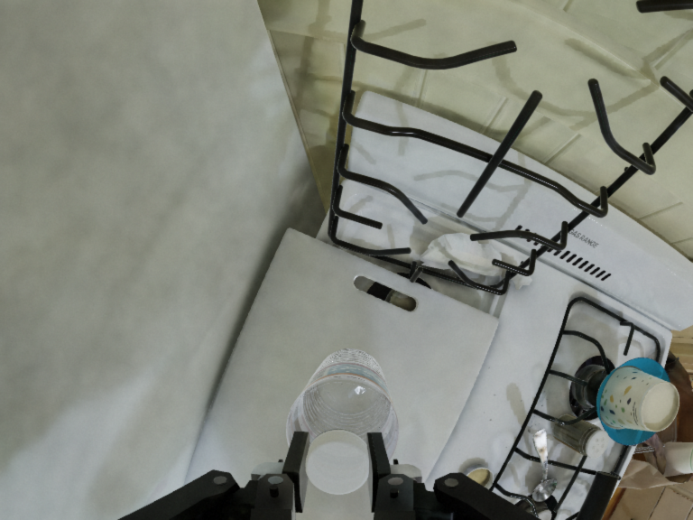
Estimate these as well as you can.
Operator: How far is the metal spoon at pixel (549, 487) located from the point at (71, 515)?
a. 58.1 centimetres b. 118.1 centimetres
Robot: a
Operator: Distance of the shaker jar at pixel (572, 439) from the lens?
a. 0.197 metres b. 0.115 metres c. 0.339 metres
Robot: c
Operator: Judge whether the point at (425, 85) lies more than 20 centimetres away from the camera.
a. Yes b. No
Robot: a
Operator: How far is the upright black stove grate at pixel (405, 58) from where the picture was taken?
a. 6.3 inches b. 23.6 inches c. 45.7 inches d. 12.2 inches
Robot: a
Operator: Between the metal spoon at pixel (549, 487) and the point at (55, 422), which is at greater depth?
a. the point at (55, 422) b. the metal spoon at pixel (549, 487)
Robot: b
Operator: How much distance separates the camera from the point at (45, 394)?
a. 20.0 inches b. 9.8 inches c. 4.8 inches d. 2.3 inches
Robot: c
